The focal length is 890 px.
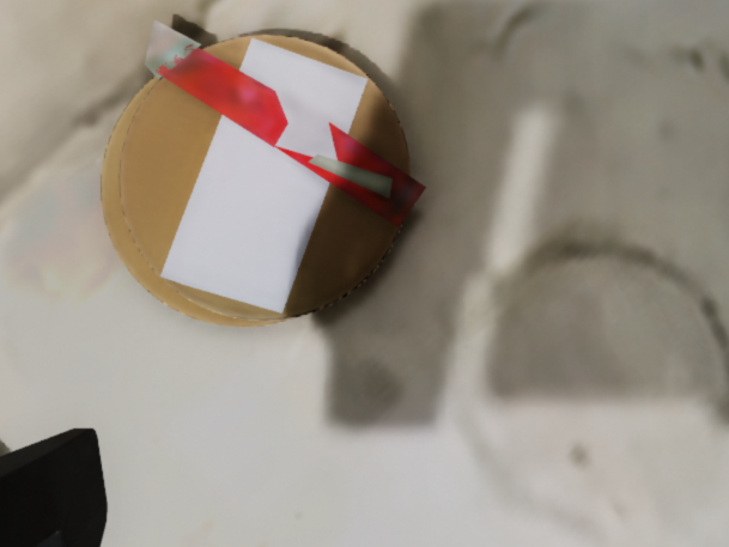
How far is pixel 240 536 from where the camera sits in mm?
168

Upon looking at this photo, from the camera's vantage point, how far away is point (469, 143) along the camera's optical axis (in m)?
0.18

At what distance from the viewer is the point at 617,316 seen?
0.17 m

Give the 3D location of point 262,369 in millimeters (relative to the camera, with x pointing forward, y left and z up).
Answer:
(171, 20, -18)

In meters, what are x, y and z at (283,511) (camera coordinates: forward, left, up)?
(0.168, 0.015, -0.045)

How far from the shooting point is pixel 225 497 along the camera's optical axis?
16.9 cm

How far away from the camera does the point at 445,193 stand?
175mm

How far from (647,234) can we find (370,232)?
0.178 feet

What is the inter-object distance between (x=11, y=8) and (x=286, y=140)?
6.3 centimetres

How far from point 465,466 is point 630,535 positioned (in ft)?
0.11

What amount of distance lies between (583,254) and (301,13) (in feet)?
0.24

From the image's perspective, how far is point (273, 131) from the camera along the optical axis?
172mm

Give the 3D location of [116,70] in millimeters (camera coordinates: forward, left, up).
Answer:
(179, 49, 40)

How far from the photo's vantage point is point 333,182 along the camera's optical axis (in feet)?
0.56

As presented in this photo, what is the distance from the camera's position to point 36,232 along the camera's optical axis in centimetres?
17.5

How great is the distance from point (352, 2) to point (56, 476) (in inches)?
4.50

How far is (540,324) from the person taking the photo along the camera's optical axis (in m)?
0.17
